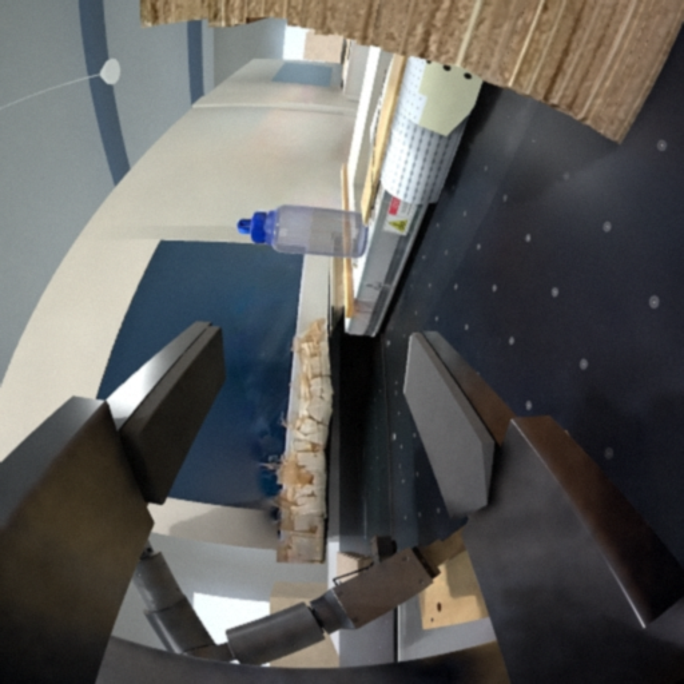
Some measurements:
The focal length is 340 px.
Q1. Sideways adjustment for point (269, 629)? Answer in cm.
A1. left 6.0

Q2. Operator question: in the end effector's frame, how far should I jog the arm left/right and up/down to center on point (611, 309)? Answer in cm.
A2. right 21.2 / down 1.8

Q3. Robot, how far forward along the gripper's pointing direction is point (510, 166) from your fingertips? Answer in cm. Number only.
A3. 29.9

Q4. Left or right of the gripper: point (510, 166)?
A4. right

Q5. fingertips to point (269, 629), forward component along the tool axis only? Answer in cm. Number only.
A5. 3.8

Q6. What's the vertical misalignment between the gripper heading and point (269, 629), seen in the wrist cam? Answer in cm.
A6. down 30.1

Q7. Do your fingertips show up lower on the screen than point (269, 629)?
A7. No

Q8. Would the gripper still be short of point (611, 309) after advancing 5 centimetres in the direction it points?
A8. Yes

